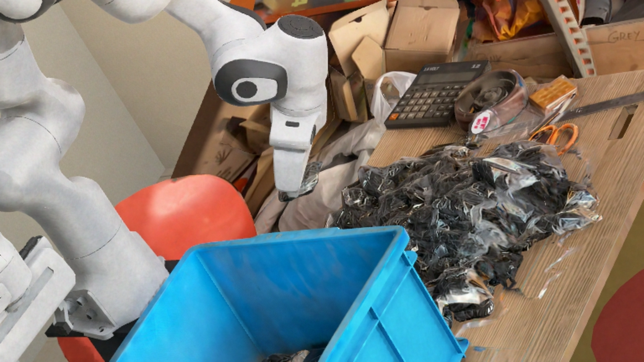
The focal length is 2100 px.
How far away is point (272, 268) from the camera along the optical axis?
325.1 cm

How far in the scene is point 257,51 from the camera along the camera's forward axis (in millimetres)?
3182

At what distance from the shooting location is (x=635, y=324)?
3556 mm

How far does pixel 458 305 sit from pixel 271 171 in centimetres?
115.9

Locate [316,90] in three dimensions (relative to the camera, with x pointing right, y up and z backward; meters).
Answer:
(-0.008, 0.140, -3.231)

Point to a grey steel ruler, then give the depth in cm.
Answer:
(576, 114), 356.0 cm

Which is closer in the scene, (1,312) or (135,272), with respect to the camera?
(1,312)

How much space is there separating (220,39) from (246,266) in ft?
1.163

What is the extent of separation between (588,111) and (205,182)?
2.732 feet

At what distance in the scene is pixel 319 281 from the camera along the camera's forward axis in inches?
126.81

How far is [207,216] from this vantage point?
4036 millimetres

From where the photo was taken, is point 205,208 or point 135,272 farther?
point 205,208

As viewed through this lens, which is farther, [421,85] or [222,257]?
[421,85]

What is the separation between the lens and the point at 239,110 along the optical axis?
177.85 inches

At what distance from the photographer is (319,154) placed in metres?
4.254

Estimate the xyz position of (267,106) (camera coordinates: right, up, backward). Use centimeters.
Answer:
(-11.4, 15.9, -445.0)

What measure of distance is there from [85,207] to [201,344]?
282 millimetres

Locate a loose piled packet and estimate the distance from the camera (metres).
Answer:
(537, 178), 3.340 metres

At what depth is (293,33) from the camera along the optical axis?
10.430ft
